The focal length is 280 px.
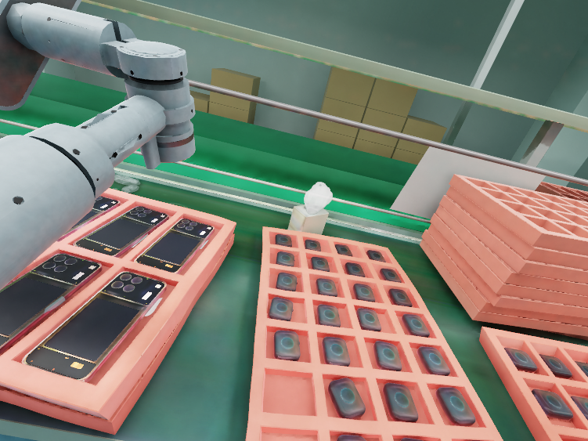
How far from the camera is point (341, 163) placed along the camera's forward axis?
1434mm

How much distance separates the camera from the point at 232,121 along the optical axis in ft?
5.50

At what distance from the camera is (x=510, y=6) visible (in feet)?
3.02

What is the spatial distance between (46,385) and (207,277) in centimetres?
24.8

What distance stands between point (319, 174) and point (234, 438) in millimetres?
926

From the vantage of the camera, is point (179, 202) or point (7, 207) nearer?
point (7, 207)

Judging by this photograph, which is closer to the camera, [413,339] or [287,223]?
[413,339]

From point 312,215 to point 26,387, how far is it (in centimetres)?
55.4

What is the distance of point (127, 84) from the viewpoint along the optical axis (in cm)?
22.9

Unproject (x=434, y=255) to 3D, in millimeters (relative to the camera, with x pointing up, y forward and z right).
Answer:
(-89, 724, 358)

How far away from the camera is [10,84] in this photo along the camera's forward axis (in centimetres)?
25.6

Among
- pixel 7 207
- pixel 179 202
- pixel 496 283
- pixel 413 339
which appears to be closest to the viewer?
pixel 7 207

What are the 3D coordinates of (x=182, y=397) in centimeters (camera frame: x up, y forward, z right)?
(-22.1, 35.6, -14.0)

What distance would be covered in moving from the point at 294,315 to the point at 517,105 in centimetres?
66.4

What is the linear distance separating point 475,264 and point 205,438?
55.8cm

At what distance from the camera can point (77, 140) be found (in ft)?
0.52

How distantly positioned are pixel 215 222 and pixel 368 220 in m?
0.47

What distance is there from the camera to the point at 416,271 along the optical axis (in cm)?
72.6

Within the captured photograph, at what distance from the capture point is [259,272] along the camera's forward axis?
1.926 feet

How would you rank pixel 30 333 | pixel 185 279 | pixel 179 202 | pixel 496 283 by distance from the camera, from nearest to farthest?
pixel 30 333 < pixel 185 279 < pixel 496 283 < pixel 179 202

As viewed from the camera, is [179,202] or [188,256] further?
[179,202]

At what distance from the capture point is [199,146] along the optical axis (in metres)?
1.09

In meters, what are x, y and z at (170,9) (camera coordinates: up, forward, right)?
(0.442, 0.589, -0.259)
